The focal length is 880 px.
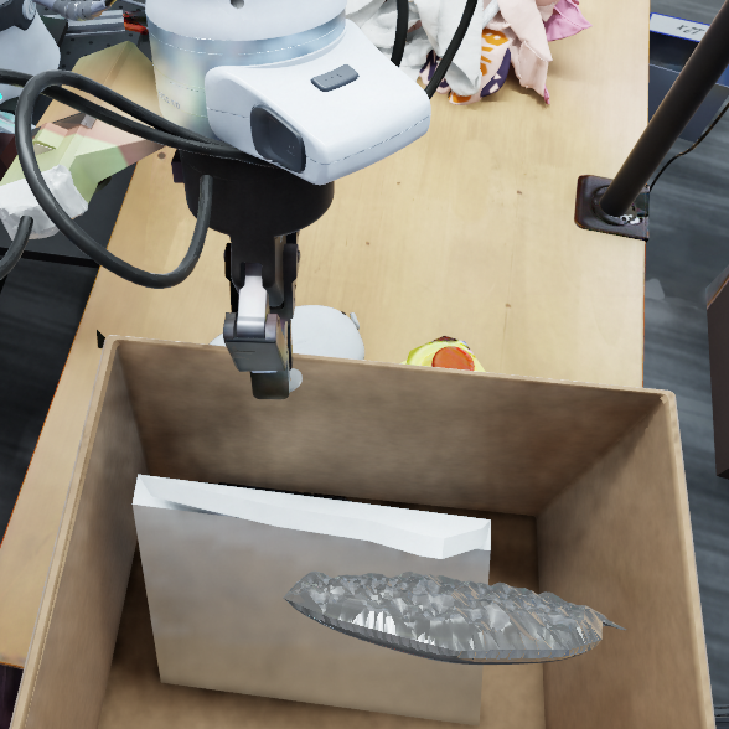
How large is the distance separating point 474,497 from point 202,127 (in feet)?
1.81

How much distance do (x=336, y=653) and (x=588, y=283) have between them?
0.51 m

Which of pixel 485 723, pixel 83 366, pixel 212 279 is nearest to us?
pixel 485 723

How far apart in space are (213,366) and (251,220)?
216 mm

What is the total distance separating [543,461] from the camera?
0.74 meters

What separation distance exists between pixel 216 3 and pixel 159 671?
0.60m

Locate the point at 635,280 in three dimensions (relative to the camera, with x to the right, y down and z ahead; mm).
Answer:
(304, -95, 1015)

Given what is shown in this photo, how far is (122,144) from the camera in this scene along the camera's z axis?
0.38m

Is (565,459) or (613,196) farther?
(613,196)

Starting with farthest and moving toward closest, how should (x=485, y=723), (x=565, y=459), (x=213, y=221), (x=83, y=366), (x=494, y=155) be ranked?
(x=494, y=155) > (x=83, y=366) > (x=485, y=723) > (x=565, y=459) > (x=213, y=221)

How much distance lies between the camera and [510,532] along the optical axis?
2.874 ft

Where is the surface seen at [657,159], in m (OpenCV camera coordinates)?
(0.306, -0.216, 0.939)

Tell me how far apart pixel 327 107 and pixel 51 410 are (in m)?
0.63

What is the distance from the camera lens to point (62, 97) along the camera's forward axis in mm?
312

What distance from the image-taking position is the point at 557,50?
1146mm

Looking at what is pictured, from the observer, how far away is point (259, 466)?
0.81 m

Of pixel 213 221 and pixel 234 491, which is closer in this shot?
pixel 213 221

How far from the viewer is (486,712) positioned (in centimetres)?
81.0

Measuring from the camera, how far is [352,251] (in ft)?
3.25

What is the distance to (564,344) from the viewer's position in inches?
38.25

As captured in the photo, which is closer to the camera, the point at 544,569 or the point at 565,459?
the point at 565,459

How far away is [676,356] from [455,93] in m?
1.12

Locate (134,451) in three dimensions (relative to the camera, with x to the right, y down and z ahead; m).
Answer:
(-0.192, 0.073, 0.731)
